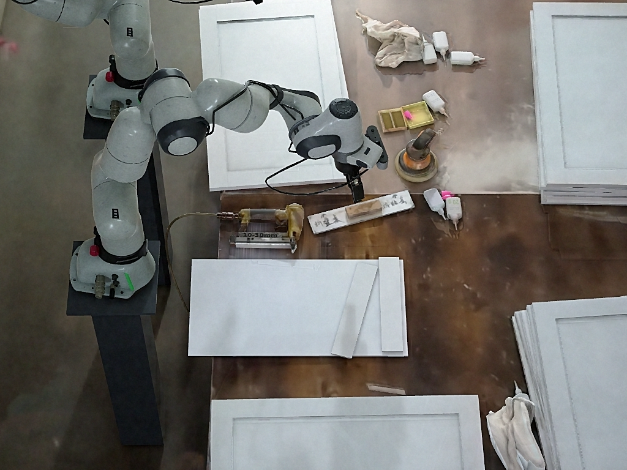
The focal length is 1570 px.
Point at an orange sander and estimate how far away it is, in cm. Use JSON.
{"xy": [417, 166], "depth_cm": 429.8}
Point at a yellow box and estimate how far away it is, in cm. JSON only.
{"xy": [419, 115], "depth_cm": 444.4}
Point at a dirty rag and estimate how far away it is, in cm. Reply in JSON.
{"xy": [389, 52], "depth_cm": 455.4}
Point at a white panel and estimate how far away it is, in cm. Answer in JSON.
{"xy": [278, 324], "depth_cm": 404.4}
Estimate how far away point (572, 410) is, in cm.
381.3
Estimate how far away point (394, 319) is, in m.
4.054
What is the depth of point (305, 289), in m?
4.106
